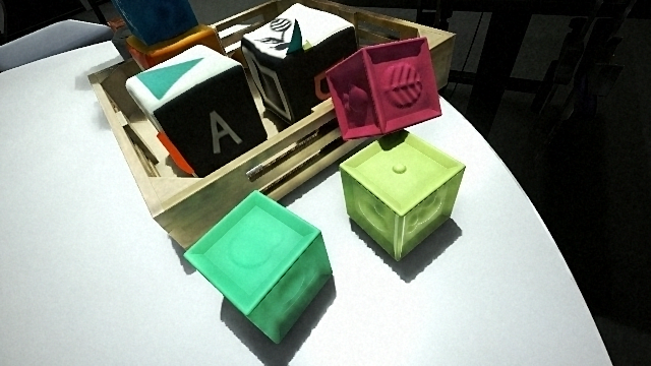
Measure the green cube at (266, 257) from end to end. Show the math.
Real size ≈ 7.5 cm
Edges: (224, 217), (311, 300)
Size in the image = √((311 − 224)² + (300 − 217)²) = 120 px
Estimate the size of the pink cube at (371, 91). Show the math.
Real size ≈ 7.4 cm
Edges: (332, 99), (435, 79)
Size in the image = √((435 − 332)² + (99 − 79)²) = 105 px
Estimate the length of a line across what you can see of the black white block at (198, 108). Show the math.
Real size ≈ 8.0 cm
Edges: (156, 134), (246, 80)
Size in the image = √((246 − 156)² + (134 − 80)²) = 105 px
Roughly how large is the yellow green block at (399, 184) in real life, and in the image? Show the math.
Real size ≈ 7.5 cm
Edges: (360, 226), (435, 147)
Size in the image = √((435 − 360)² + (226 − 147)²) = 109 px
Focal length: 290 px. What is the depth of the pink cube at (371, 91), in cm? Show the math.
Depth = focal length × real size / size in the image = 290 × 7.4 / 105 = 20.4 cm
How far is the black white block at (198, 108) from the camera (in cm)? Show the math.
Depth = focal length × real size / size in the image = 290 × 8.0 / 105 = 22.1 cm
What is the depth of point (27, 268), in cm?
23.5
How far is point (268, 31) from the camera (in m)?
0.269
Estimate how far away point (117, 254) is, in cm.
23.1
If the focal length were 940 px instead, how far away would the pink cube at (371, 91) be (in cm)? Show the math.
Depth = focal length × real size / size in the image = 940 × 7.4 / 105 = 66.2 cm
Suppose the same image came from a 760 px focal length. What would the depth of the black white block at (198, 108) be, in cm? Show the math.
Depth = focal length × real size / size in the image = 760 × 8.0 / 105 = 57.9 cm
